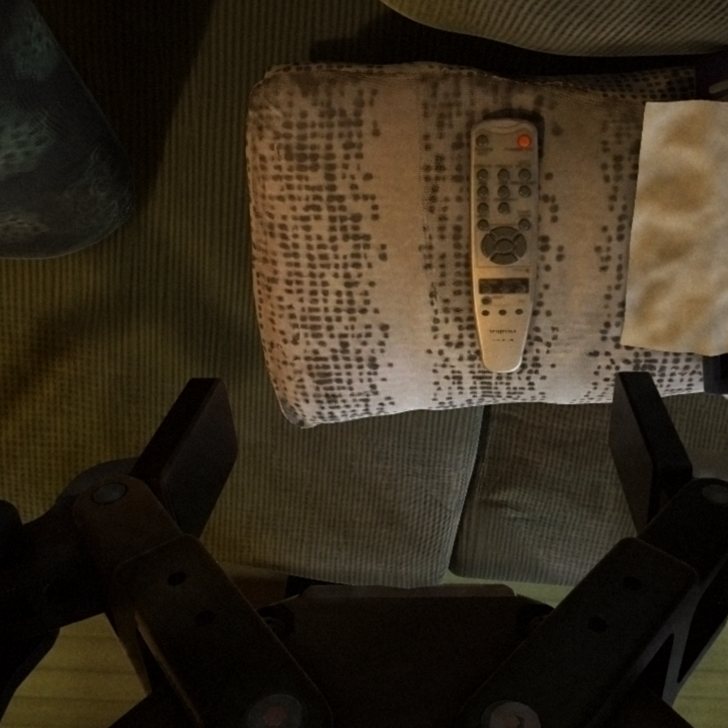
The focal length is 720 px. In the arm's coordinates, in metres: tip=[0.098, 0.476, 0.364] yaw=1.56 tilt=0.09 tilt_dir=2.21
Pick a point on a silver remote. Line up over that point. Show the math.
Silver remote: pixel (492, 242)
Where the gripper would land: (401, 158)
Gap right in the image ~ 0.058 m
Gap up in the image ~ -0.051 m
Image right, in the arm's axes = (cos(yaw), sin(yaw)) = (cos(1.56), sin(1.56)) = (0.011, 1.000)
Image up, in the arm's axes = (-sin(yaw), cos(yaw)) = (-1.000, 0.011)
Move = gap right * image right + gap up * image up = 0.058 * (0.011, 1.000) + (-0.051) * (-1.000, 0.011) = (0.052, 0.057) m
Goal = tip + move = (0.098, 0.476) + (0.052, 0.057) = (0.150, 0.533) m
Distance to move = sqrt(0.052**2 + 0.057**2) = 0.077 m
Lined up already (within 0.02 m)? 0.077 >= 0.02, so no
